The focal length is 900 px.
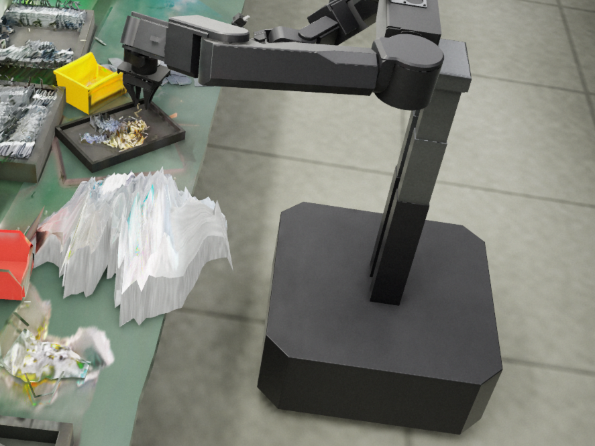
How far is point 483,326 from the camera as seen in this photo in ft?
7.820

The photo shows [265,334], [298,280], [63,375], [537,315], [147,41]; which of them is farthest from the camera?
[537,315]

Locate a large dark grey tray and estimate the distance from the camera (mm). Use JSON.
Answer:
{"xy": [18, 172], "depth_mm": 1800}

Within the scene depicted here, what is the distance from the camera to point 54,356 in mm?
1498

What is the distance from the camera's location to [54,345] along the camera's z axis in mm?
1520

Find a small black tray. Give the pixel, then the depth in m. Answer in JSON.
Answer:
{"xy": [155, 117], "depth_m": 2.033}

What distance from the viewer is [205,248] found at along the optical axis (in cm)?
169.8

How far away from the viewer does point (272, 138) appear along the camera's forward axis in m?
3.310

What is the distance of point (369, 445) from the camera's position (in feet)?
7.713

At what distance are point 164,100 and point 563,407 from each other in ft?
4.592

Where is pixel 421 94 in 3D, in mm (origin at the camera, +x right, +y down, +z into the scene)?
(243, -252, 1755)

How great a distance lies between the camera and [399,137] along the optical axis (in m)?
3.429

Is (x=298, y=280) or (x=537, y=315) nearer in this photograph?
(x=298, y=280)

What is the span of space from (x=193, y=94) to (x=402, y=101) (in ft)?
1.969

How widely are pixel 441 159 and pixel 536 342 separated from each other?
898 mm

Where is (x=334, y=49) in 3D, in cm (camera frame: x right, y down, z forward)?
(7.1, -33.2, 171.8)

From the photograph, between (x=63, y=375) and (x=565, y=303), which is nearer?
(x=63, y=375)

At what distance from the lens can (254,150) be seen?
3.240m

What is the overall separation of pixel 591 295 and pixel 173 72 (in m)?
1.561

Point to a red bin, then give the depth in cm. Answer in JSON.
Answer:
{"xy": [3, 271], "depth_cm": 152.7}
